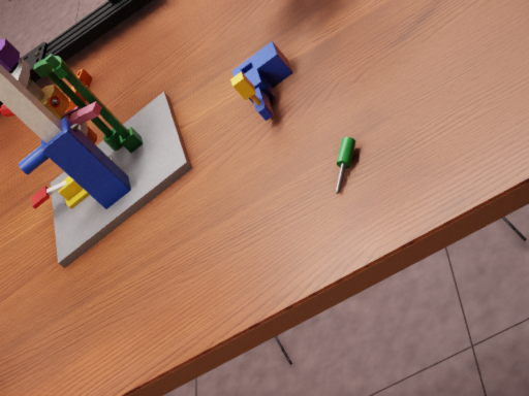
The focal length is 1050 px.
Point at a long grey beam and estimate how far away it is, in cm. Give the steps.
Location: (38, 116)
Endpoints: (8, 71), (48, 142)
Size in pixels = sqrt((48 - 8)^2 + (142 - 71)^2) = 81 px
Physical size ≈ 9.2 cm
Depth = focal length * physical size / size in pixels = 1050 * 9.2 / 81 = 119.3 cm
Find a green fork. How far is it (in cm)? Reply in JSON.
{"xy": [53, 70], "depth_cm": 123.2}
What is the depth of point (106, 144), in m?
1.38
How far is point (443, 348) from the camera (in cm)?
182.8
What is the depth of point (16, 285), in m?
1.31
